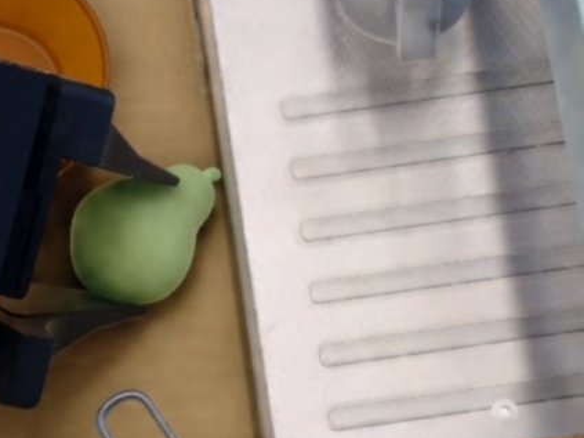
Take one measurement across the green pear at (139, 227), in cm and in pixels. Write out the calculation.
Actual span ≈ 3.9 cm
Edges: (74, 211), (195, 241)
Span in pixels = √((195 - 74)² + (241 - 211)²) = 125 px
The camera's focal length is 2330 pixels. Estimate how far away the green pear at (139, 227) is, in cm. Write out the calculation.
Distance = focal length × actual span / span in pixels = 2330 × 3.9 / 125 = 72.7 cm
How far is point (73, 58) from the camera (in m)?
0.765
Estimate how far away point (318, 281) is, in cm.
65.8
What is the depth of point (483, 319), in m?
0.655
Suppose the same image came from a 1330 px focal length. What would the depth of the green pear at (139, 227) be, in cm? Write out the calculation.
Distance = focal length × actual span / span in pixels = 1330 × 3.9 / 125 = 41.5 cm
